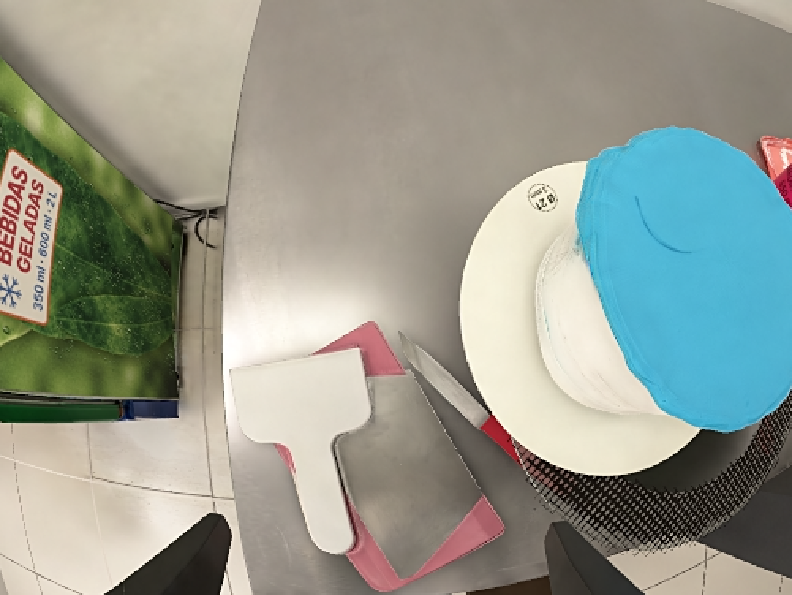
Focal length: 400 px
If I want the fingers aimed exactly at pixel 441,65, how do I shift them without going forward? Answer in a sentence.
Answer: That's 4.2 cm right and 19.6 cm up.
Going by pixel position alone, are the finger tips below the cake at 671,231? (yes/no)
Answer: Yes.
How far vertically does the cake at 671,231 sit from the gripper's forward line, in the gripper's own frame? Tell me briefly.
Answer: Around 6.7 cm up, I think.
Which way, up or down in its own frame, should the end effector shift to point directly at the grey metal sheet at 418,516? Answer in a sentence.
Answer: Move the gripper down.
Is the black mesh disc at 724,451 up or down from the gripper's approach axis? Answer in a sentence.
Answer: Move down.
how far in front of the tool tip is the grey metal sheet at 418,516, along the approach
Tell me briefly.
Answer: About 14.6 cm, forward only.
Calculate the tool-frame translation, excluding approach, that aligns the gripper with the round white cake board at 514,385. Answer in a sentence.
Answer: Go 6.6 cm right and 3.3 cm down.
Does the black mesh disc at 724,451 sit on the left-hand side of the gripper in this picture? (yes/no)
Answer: no
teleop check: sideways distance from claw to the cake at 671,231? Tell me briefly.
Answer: For the cake at 671,231: 11.4 cm right.
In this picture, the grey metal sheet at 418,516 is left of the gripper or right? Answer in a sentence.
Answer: That's right.
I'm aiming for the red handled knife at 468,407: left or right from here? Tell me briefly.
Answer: Right.
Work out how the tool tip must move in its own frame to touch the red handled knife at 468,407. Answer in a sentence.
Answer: Shift 5.3 cm right, 10.2 cm down and 19.8 cm forward.
